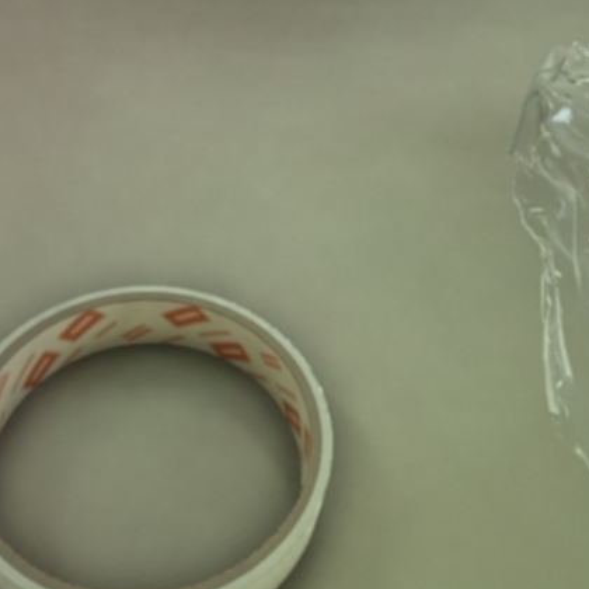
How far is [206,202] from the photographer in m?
0.26

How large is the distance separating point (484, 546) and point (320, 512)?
0.130 ft

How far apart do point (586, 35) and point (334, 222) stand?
0.536 ft

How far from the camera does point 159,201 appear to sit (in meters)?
0.26

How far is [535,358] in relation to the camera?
23.3cm

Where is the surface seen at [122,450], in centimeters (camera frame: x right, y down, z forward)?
(-4.2, 3.8, 20.0)

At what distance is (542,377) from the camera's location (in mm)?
229

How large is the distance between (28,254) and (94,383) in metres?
0.05

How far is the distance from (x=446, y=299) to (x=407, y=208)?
3.8 centimetres

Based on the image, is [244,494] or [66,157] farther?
[66,157]

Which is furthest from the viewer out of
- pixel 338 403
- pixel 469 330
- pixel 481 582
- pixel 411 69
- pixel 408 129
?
pixel 411 69

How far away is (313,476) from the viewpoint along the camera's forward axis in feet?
0.59

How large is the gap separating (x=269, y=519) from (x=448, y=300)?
8.8 cm

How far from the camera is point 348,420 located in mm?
213

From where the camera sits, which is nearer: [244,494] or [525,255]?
[244,494]

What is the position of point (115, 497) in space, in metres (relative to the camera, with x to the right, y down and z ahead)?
(-0.042, 0.048, 0.193)

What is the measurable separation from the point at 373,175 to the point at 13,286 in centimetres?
12.0

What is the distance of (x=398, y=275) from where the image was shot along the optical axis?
0.25 m

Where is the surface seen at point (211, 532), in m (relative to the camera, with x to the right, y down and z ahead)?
(-0.019, 0.055, 0.190)

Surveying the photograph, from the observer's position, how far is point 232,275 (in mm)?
240

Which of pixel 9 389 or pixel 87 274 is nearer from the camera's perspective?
pixel 9 389

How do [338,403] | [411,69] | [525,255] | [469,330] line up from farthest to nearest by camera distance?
[411,69], [525,255], [469,330], [338,403]

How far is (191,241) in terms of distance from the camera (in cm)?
24.7
